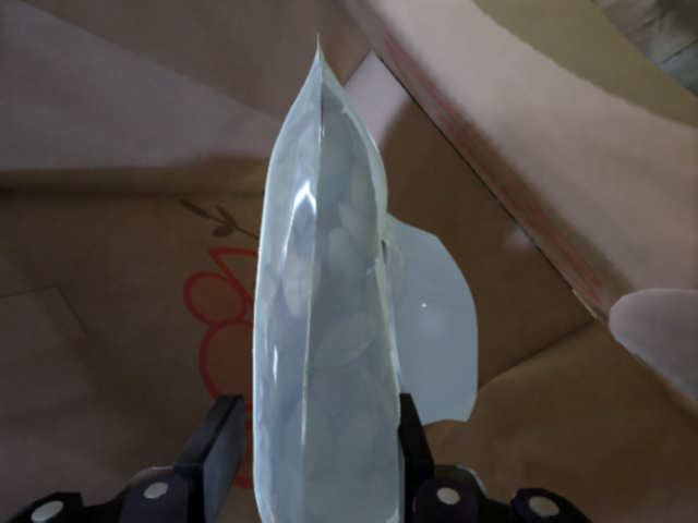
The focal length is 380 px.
What distance separates the spot at [265, 57] from the camera in m? No need to be exact. Tell me briefly. Answer: Roughly 0.22 metres.
Estimate the camera's range to the spot at [154, 16]. Give it in m. No need to be exact. Tell me briefly. Answer: 0.15 metres or so.
Identify the one closer to the camera: the spot at [495, 246] or the spot at [91, 210]. Tell me briefly. Answer: Looks like the spot at [91, 210].
